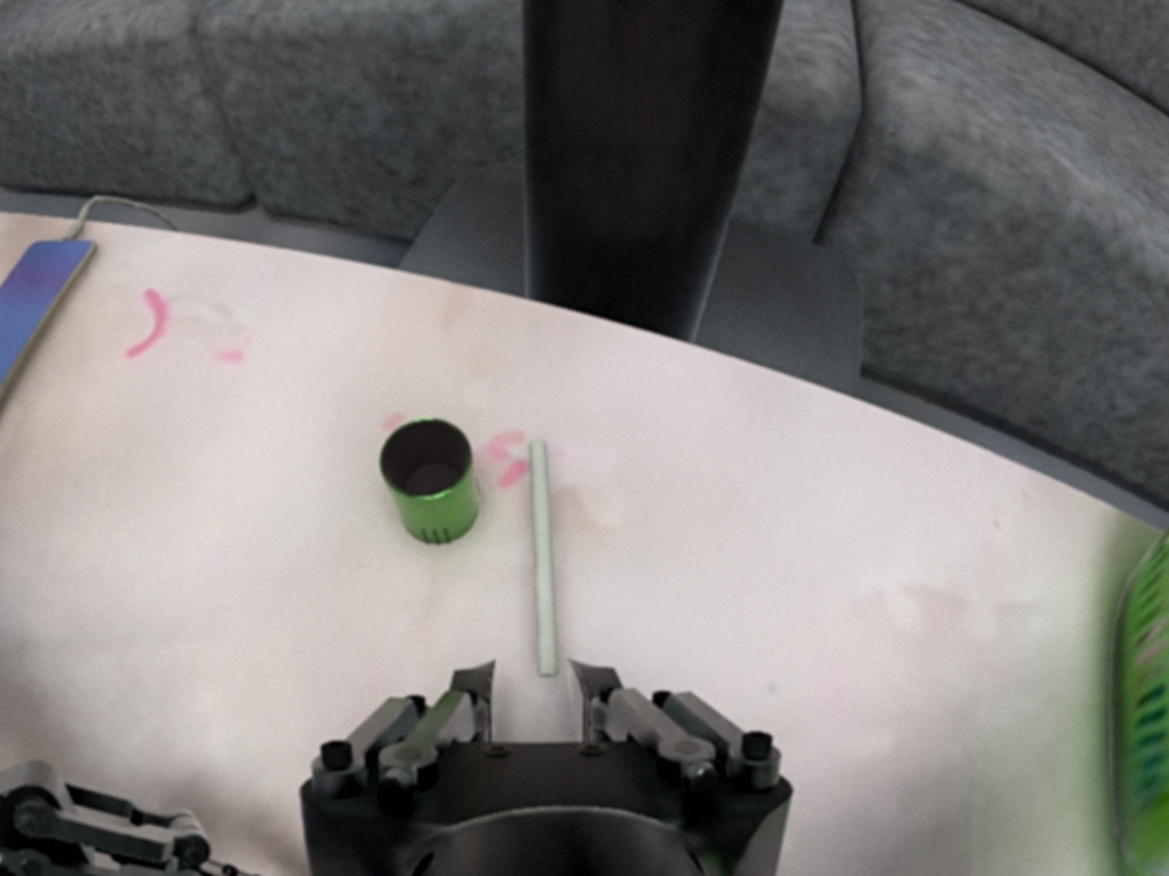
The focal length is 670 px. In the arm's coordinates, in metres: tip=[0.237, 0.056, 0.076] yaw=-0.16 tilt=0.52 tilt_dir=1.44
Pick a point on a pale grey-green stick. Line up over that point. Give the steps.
Pale grey-green stick: at (544, 613)
Going straight down, the gripper lands at: (530, 681)
Offset right in the image ≈ 0.007 m
Offset up in the image ≈ 0.026 m
Image right, in the arm's axes = (cos(yaw), sin(yaw)) = (cos(-0.16), sin(-0.16)) = (0.987, -0.159)
Image up, in the arm's axes = (-sin(yaw), cos(yaw)) = (0.159, 0.987)
Move = offset right × image right + offset up × image up = 0.007 × (0.987, -0.159) + 0.026 × (0.159, 0.987) = (0.011, 0.025) m
Target = tip + move = (0.237, 0.056) + (0.011, 0.025) = (0.248, 0.081) m
Distance to move = √(0.011² + 0.025²) = 0.027 m
Lined up before the move (within 0.02 m)? 0.027 ≥ 0.02, so no
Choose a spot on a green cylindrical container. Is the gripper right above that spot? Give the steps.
Green cylindrical container: at (437, 446)
Going straight down, the gripper lands at: (530, 681)
Offset right in the image ≈ -0.036 m
Offset up in the image ≈ 0.090 m
Image right, in the arm's axes = (cos(yaw), sin(yaw)) = (cos(-0.16), sin(-0.16)) = (0.987, -0.159)
Image up, in the arm's axes = (-sin(yaw), cos(yaw)) = (0.159, 0.987)
Move = offset right × image right + offset up × image up = -0.036 × (0.987, -0.159) + 0.090 × (0.159, 0.987) = (-0.021, 0.095) m
Target = tip + move = (0.237, 0.056) + (-0.021, 0.095) = (0.216, 0.151) m
Distance to move = √((-0.021)² + 0.095²) = 0.097 m
Lined up (within 0.02 m)? 0.097 ≥ 0.02, so no
